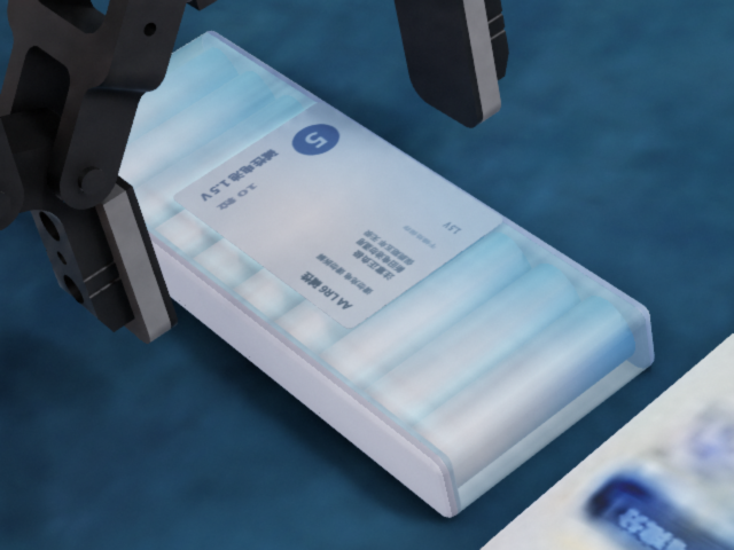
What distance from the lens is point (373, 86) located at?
47.3 centimetres

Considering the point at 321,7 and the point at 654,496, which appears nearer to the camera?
the point at 654,496

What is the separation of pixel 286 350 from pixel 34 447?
0.185 feet

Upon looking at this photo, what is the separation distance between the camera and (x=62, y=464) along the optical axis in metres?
0.401

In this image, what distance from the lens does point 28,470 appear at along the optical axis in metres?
0.402

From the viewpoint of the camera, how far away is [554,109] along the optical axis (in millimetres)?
455

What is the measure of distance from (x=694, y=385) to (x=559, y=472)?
4.3 cm

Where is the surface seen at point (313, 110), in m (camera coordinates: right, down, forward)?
(-0.012, -0.036, 0.444)

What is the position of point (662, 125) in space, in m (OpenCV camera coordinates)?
(0.065, -0.033, 0.445)

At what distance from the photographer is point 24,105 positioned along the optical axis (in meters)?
0.367

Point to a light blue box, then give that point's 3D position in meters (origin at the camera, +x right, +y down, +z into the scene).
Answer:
(469, 299), at (0.020, 0.005, 0.392)

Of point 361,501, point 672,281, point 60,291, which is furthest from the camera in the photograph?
point 60,291

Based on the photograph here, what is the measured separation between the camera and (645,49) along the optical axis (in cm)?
46.5

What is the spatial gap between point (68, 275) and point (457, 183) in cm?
9.9

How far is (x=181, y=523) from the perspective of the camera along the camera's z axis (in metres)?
0.385

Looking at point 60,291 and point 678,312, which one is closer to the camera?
point 678,312

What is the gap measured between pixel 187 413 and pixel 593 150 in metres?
0.108

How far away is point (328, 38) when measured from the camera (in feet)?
1.608
